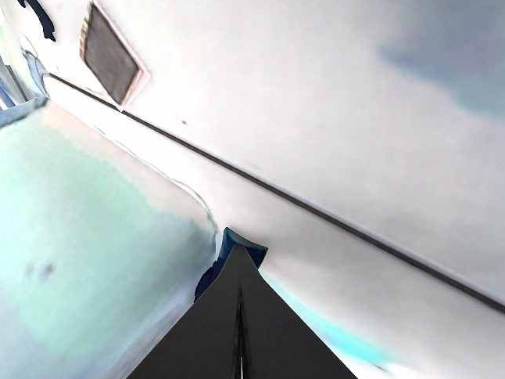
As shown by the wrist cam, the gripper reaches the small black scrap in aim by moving up.
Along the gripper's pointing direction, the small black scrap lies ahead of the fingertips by 19 mm.
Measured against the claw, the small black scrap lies left.
